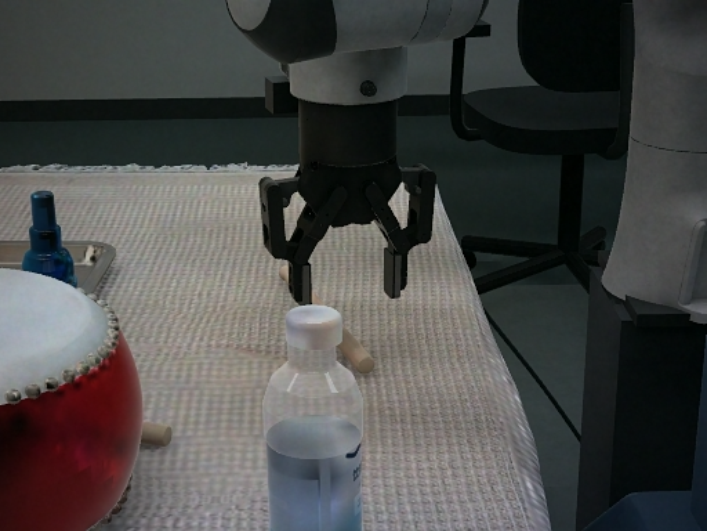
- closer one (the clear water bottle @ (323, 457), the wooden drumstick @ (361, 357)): the clear water bottle
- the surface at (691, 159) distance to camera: 111.7 centimetres
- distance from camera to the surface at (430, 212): 103.3 centimetres
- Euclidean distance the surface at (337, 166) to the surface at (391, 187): 4.8 centimetres
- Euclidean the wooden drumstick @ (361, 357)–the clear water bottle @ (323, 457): 32.6 centimetres
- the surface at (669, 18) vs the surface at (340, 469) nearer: the surface at (340, 469)
